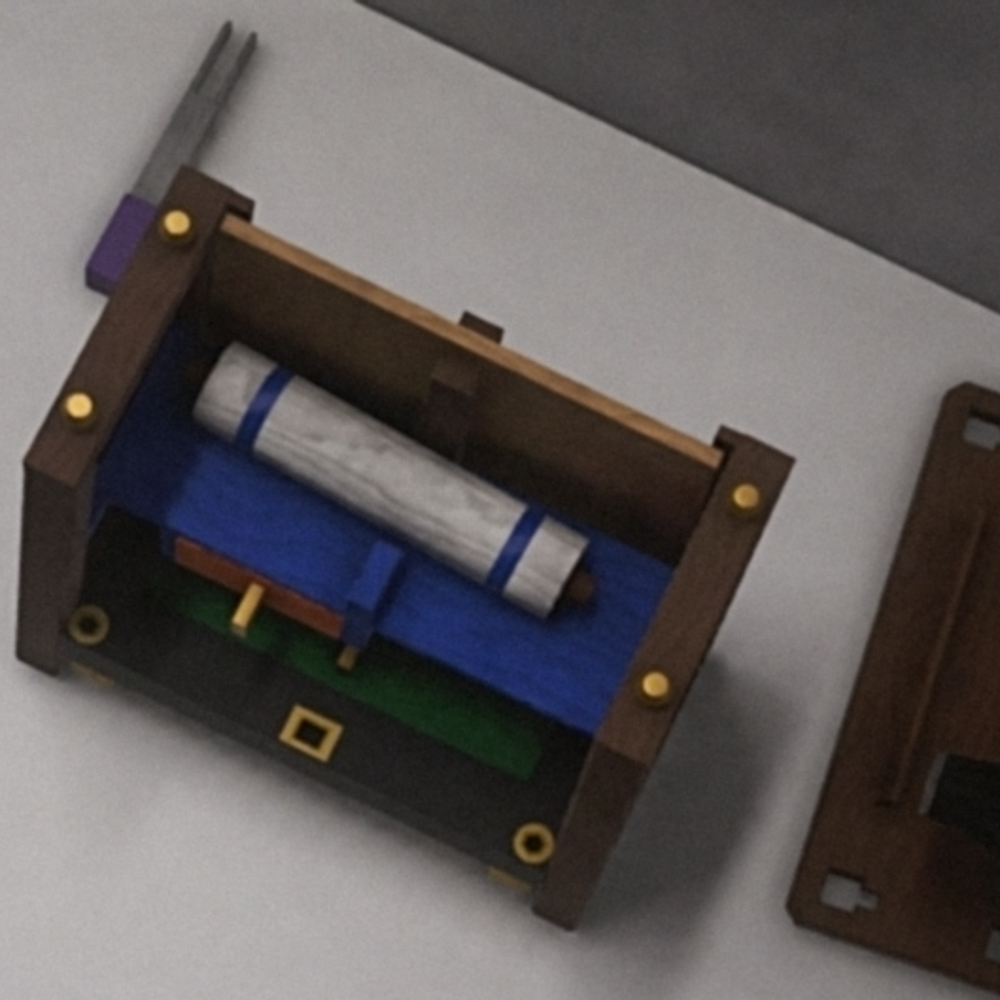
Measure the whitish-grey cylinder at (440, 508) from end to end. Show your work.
Physical span ~ 13.2 cm
Edge pixels: (187, 365), (591, 593)
Span in the image = sqrt((591 - 187)**2 + (593 - 365)**2) = 464 px
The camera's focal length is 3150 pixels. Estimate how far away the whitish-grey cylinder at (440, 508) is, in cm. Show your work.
Depth = focal length * physical span / span in the image = 3150 * 13.2 / 464 = 89.6 cm
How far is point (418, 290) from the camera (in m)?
1.066
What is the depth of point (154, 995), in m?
1.014
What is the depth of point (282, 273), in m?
0.846
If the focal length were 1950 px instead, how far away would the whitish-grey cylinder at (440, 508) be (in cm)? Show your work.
Depth = focal length * physical span / span in the image = 1950 * 13.2 / 464 = 55.5 cm
